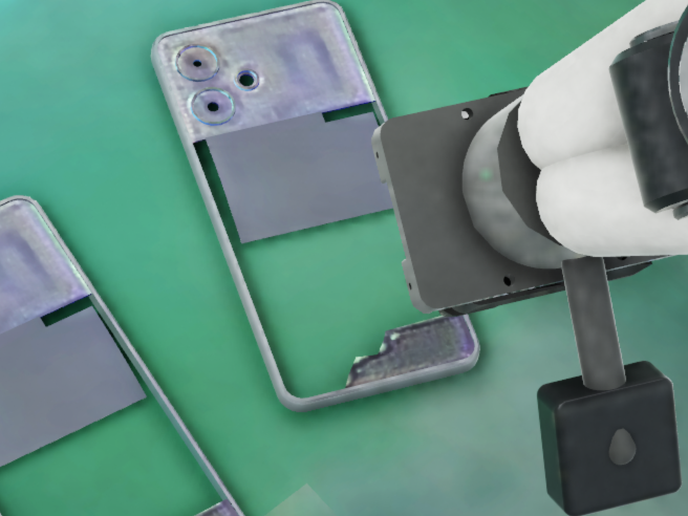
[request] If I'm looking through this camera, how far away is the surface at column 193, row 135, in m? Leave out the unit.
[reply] 1.42
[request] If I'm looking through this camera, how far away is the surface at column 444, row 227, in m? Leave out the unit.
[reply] 1.26
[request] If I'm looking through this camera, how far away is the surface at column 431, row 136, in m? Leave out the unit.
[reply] 1.26
